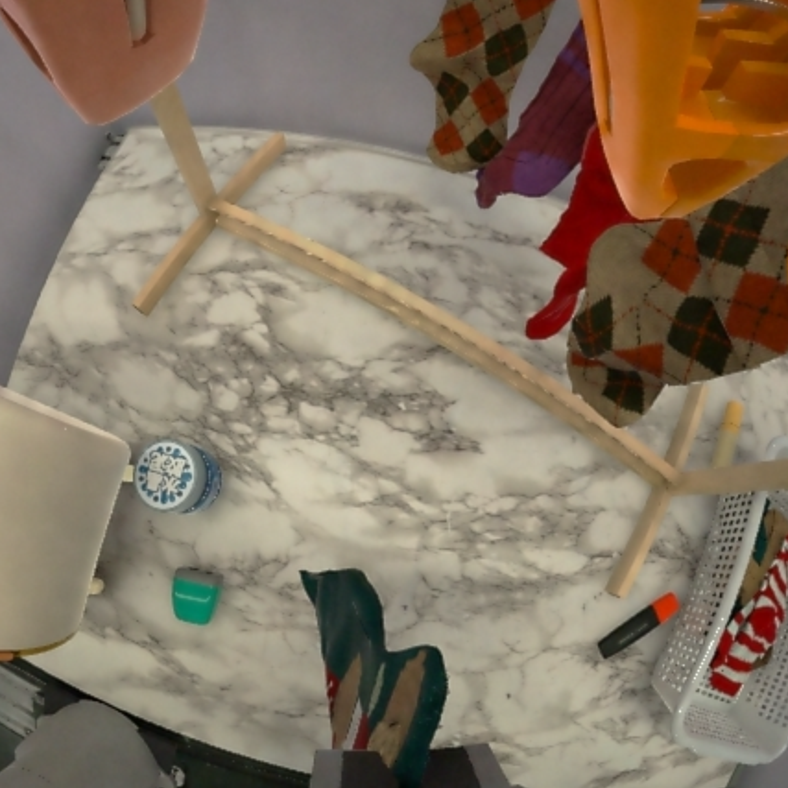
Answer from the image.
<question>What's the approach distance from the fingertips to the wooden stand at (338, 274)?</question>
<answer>about 35.2cm</answer>
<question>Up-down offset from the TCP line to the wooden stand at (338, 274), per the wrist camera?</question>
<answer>up: 26.9cm</answer>
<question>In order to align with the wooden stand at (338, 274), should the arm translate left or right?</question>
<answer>left</answer>
